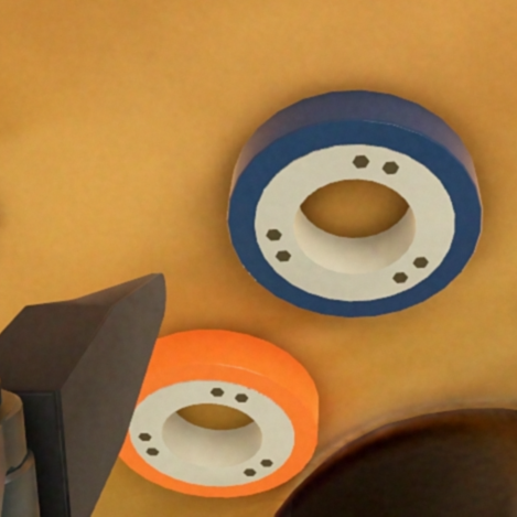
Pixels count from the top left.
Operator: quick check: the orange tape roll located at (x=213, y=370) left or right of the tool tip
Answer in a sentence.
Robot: It's left for the orange tape roll located at (x=213, y=370).
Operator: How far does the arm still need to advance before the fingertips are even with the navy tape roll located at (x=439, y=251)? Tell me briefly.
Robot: Close to 1.2 in.
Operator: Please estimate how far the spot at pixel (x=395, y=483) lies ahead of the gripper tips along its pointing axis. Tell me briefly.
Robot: Something like 2.0 in.
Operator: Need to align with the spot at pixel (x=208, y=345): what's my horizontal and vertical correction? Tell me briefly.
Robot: About 1.3 in left and 1.3 in down.
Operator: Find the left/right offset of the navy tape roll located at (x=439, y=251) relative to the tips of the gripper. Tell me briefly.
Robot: Maybe 0.7 in right.
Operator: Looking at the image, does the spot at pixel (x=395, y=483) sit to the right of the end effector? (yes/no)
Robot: yes
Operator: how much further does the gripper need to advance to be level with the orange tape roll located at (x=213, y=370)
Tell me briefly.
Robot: 1.8 in ahead.
